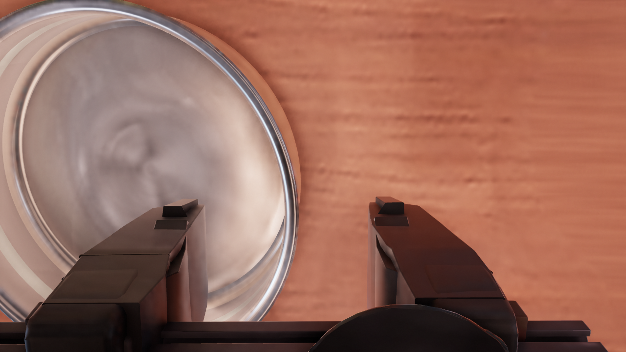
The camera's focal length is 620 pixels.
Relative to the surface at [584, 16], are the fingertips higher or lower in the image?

Lower.

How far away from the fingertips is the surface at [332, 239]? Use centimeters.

About 3.9 centimeters.

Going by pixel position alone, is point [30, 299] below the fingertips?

Yes.

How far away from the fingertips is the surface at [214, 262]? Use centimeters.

About 5.1 centimeters.

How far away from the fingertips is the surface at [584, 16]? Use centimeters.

About 8.9 centimeters.

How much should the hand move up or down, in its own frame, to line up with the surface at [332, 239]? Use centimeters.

1.2 centimeters down.

